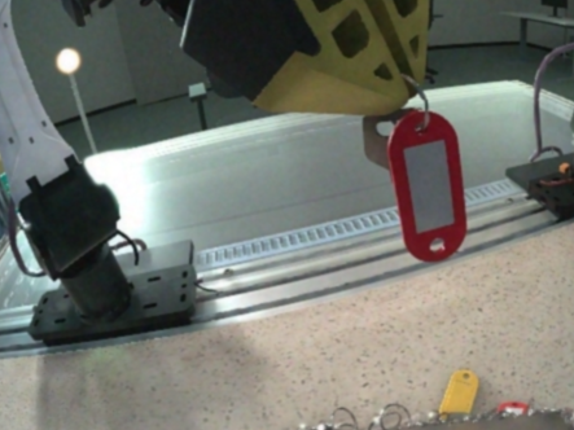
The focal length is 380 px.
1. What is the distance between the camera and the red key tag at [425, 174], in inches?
4.3 in.
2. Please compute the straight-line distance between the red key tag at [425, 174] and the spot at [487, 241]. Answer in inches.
12.8 in.
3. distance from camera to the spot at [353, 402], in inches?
10.2 in.
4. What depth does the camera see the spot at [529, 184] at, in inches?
16.3 in.
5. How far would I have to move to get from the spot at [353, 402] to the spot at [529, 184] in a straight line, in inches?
13.7 in.
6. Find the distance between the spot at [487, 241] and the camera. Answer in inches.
14.9 in.
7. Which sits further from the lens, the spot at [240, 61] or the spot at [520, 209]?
The spot at [520, 209].
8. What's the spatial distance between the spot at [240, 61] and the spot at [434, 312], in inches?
11.5 in.
